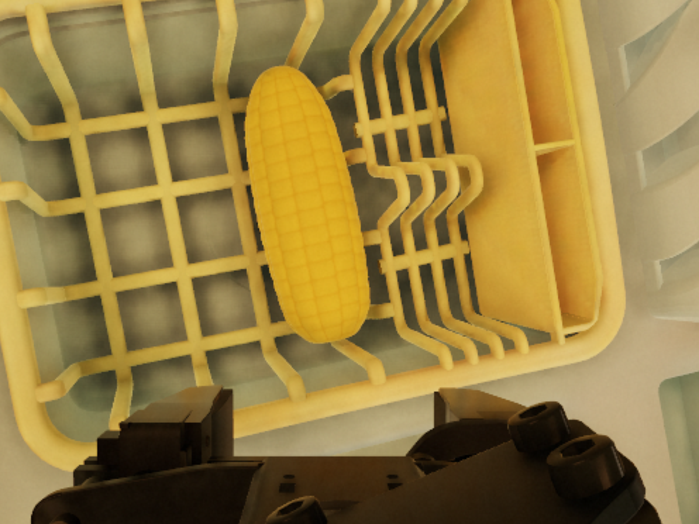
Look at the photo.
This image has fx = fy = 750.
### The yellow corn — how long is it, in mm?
89 millimetres.

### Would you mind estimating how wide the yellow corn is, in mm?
32 millimetres.

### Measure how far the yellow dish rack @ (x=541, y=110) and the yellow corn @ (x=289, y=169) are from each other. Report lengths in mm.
83 millimetres.

